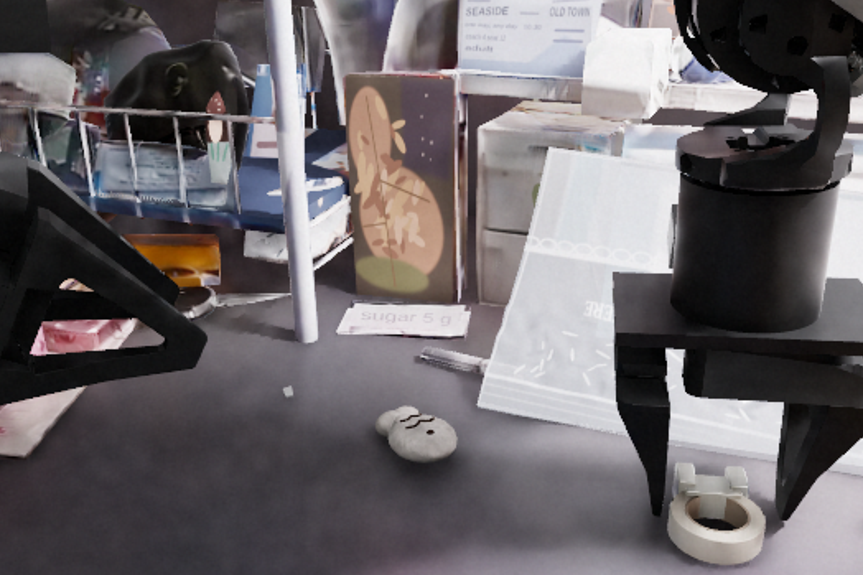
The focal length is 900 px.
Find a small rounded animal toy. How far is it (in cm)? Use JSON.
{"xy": [430, 437], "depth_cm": 43.9}
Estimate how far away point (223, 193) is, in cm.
57.1
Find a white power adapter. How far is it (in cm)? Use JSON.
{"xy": [620, 71], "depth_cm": 48.6}
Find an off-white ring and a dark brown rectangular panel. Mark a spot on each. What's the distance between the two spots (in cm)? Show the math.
Off-white ring: at (684, 506), depth: about 39.1 cm
Dark brown rectangular panel: at (425, 251), depth: about 61.5 cm
Difference across the image: about 16.4 cm
Depth difference = 61.5 - 39.1 = 22.4 cm
Distance = sqrt(difference across the image^2 + depth difference^2) = sqrt(16.4^2 + 22.4^2) = 27.8 cm
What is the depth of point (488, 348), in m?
0.562
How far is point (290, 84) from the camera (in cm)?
51.1
